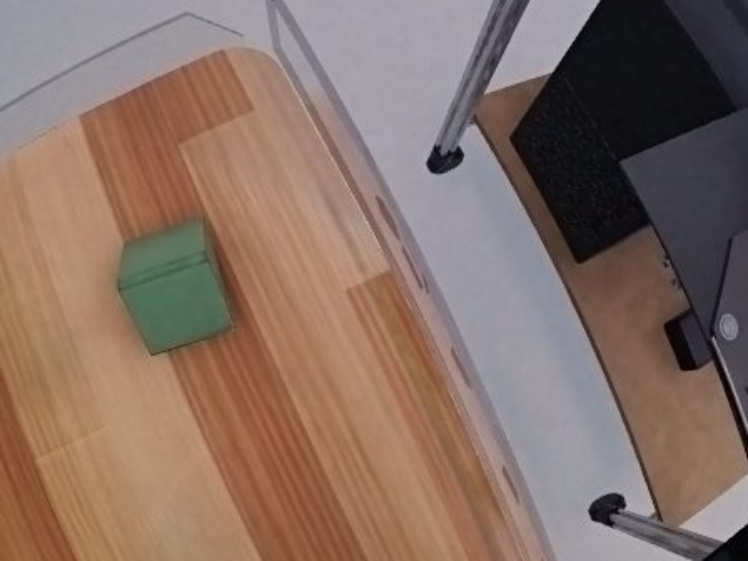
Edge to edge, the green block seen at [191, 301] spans 31 millimetres.
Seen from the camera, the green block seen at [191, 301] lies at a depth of 167 millimetres.
